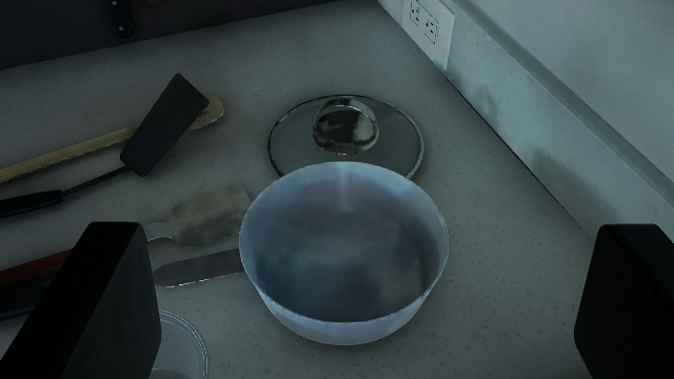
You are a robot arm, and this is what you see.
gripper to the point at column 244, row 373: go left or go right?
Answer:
left
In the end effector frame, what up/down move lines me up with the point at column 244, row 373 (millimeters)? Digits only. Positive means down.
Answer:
326
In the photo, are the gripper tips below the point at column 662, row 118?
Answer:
yes
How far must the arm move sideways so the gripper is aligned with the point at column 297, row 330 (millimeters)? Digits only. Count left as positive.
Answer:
37
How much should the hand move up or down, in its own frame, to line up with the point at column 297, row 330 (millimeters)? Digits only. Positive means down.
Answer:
291
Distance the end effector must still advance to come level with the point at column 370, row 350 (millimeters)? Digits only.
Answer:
316
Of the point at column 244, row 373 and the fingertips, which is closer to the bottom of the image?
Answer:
the point at column 244, row 373
